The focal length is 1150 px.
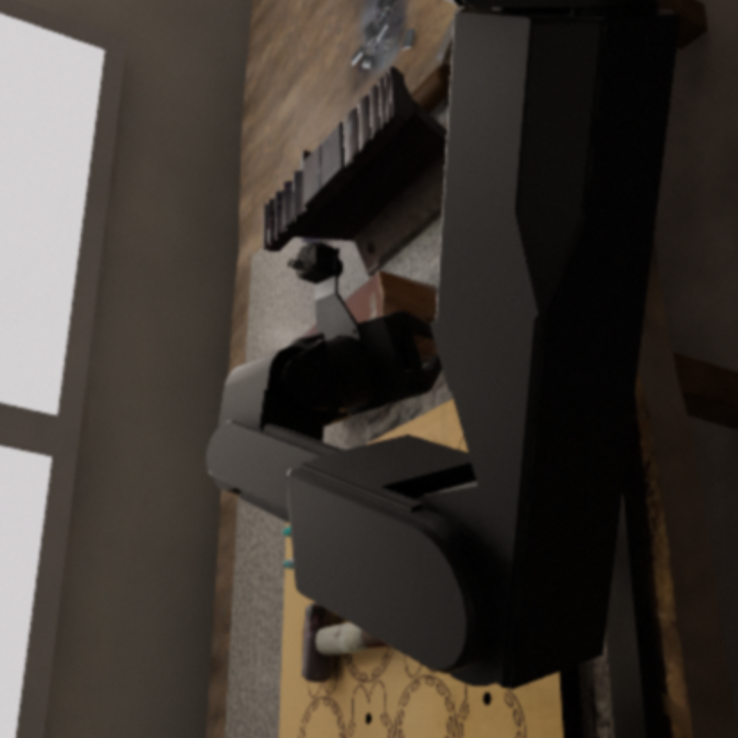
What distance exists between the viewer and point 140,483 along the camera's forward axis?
1607 millimetres

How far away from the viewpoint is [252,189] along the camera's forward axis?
1694mm

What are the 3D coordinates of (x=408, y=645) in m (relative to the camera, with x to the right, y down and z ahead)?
(0.018, 0.145, 0.621)

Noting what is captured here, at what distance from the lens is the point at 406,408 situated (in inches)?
45.10

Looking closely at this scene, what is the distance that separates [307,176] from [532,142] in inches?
27.30

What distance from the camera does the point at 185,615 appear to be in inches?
62.13

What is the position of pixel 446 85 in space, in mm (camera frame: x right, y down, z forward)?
(73, -289, 1192)

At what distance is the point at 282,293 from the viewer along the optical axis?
1.45 meters

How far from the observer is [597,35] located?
1.622ft

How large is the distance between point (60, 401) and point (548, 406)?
1136 millimetres

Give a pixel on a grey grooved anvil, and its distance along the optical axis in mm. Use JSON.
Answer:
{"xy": [372, 205], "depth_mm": 1220}

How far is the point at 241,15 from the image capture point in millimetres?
2028

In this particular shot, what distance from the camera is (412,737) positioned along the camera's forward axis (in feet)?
3.24
